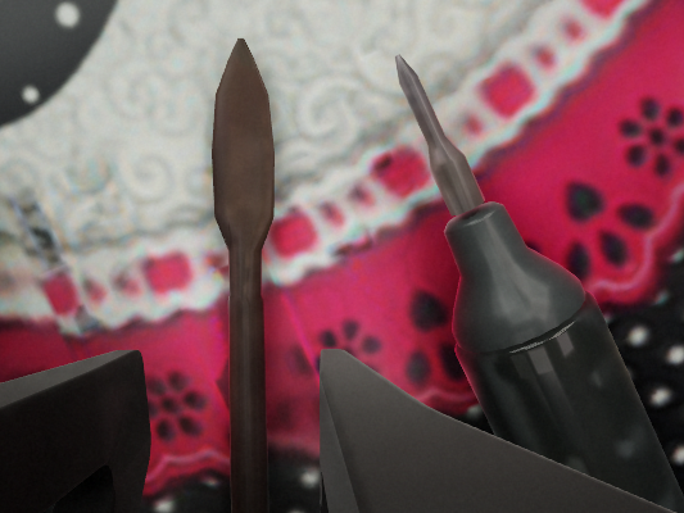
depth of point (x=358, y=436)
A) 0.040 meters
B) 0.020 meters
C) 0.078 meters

A)

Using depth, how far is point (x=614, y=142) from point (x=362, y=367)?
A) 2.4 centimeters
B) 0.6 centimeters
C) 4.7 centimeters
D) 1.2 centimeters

C)

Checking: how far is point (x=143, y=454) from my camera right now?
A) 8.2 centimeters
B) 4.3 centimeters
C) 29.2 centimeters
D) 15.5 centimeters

A)

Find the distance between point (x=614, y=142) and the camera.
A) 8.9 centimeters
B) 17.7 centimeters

A)

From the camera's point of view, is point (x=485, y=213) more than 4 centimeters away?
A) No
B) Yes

B)

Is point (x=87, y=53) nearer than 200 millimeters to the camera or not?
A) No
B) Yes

B)

